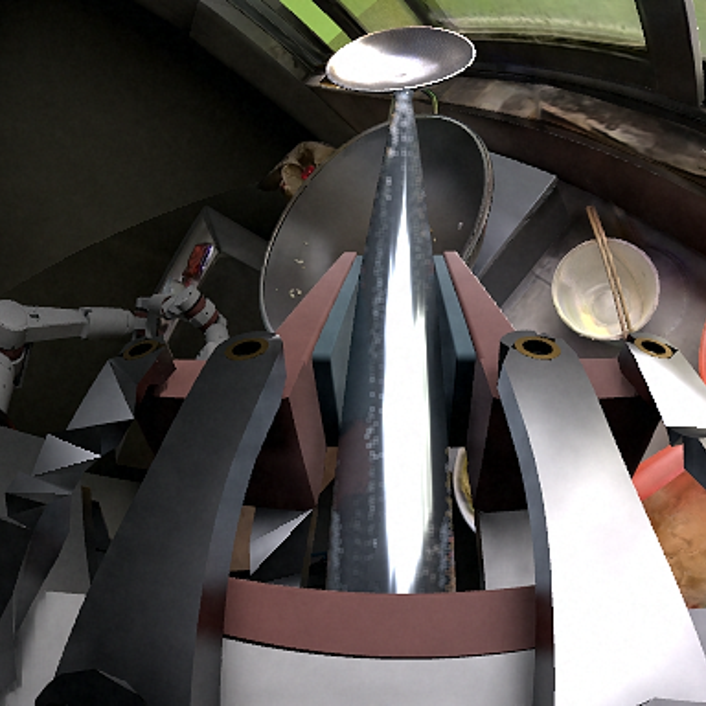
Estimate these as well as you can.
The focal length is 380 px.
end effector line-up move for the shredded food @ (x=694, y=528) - 11.3 inches right / 9.6 inches down
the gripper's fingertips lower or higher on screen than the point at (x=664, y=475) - higher
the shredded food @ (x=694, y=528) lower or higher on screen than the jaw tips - lower
